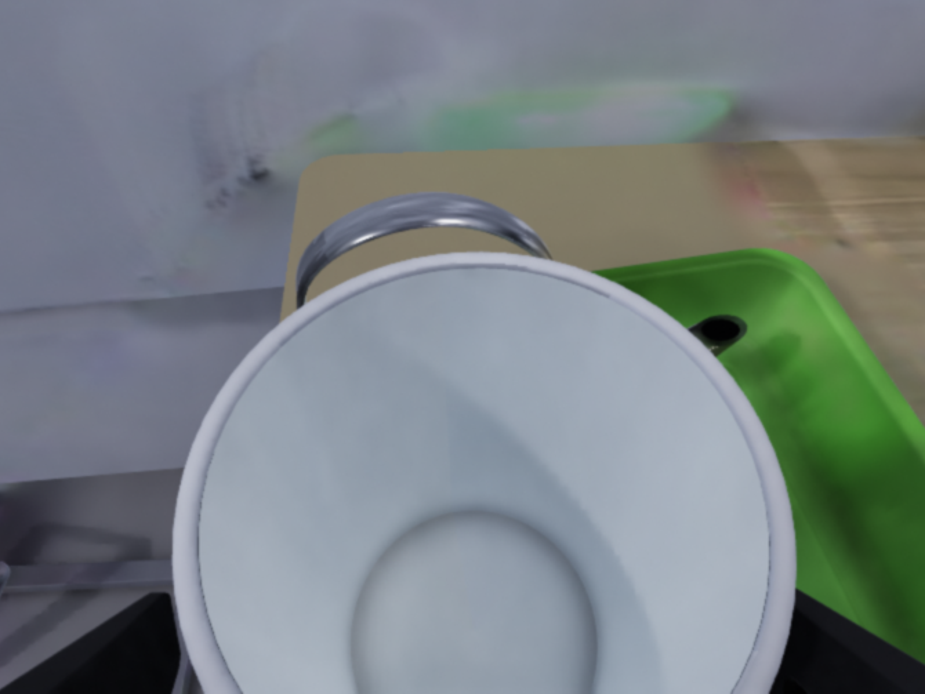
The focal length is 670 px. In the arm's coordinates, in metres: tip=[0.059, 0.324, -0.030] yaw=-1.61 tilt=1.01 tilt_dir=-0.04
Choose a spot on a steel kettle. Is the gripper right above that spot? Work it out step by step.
Steel kettle: at (392, 221)
Spot straight below the gripper: (459, 666)
Error right in the image ≈ -0.018 m
Error up in the image ≈ 0.106 m
Image right, in the arm's axes = (cos(yaw), sin(yaw)) = (cos(-1.61), sin(-1.61)) = (-0.039, -0.999)
Image up, in the arm's axes = (-sin(yaw), cos(yaw)) = (0.999, -0.039)
Move = error right × image right + error up × image up = -0.018 × (-0.039, -0.999) + 0.106 × (0.999, -0.039) = (0.107, 0.014) m
Target = tip + move = (0.059, 0.324) + (0.107, 0.014) = (0.166, 0.338) m
Distance to move = √(0.107² + 0.014²) = 0.108 m
Lined up (within 0.02 m)? 0.108 ≥ 0.02, so no
